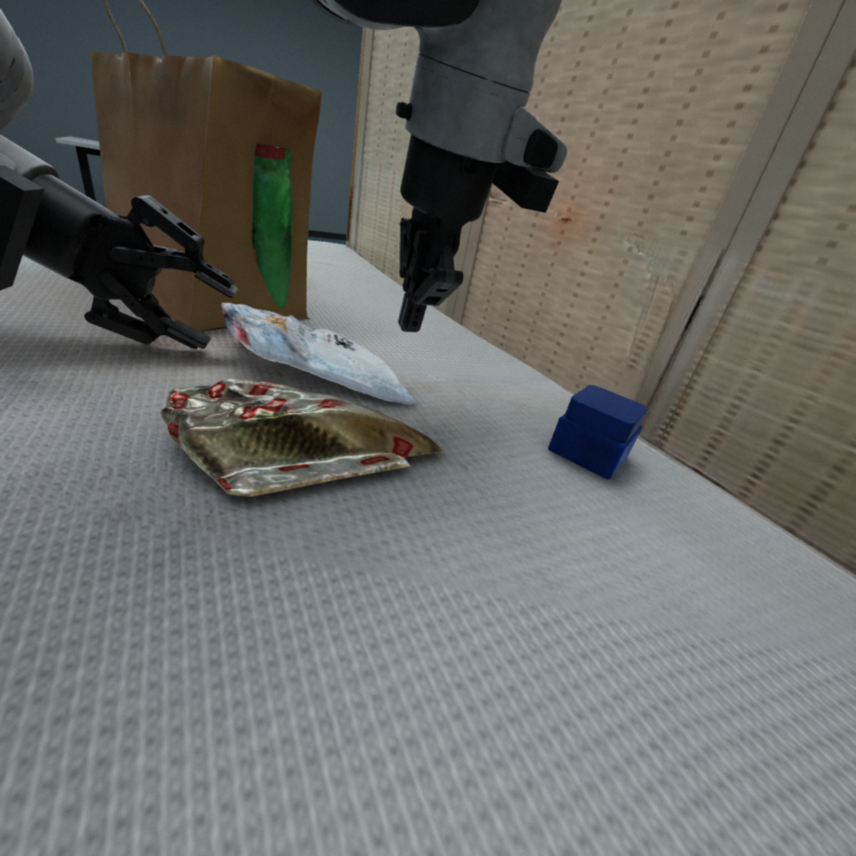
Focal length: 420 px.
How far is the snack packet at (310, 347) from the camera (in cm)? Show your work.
Physical size ≈ 19.1 cm
Edges: (224, 317), (397, 379)
Apparent size = √((397 − 224)² + (379 − 317)²) = 184 px
Depth = focal length × physical size / apparent size = 420 × 19.1 / 184 = 43.6 cm
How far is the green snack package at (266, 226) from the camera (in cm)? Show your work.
Physical size ≈ 5.0 cm
Edges: (252, 226), (292, 226)
Apparent size = 292 − 252 = 40 px
Depth = focal length × physical size / apparent size = 420 × 5.0 / 40 = 52.5 cm
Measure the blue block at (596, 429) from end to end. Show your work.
Physical size ≈ 8.0 cm
Edges: (579, 465), (615, 393)
Apparent size = √((615 − 579)² + (465 − 393)²) = 80 px
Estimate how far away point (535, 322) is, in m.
0.775
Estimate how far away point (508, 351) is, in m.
0.840
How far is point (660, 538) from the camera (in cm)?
32.8
